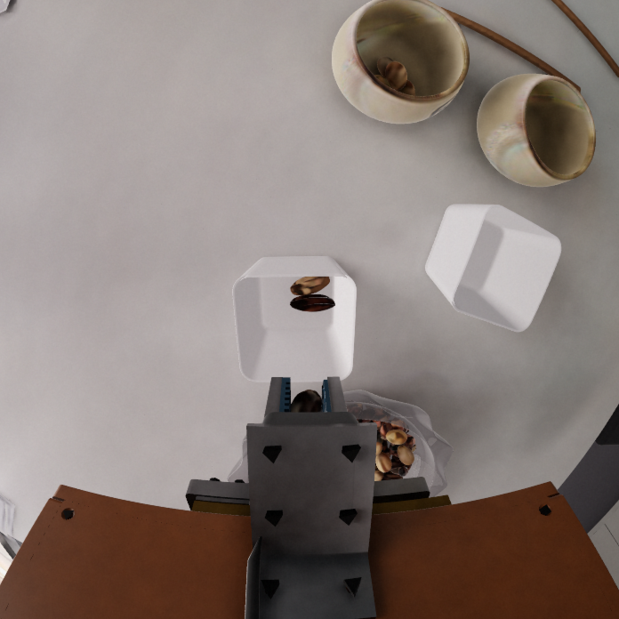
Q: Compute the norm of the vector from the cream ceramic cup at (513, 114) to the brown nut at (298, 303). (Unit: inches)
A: Best guess: 7.1 in.
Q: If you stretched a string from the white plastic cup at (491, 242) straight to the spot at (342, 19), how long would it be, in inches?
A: Best guess: 7.6 in.
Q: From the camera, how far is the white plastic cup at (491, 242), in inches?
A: Estimated at 9.1 in.
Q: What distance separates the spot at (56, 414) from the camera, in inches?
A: 11.3 in, roughly.
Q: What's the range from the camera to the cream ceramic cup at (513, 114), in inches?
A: 5.9 in.
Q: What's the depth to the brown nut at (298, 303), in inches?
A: About 8.9 in from the camera.
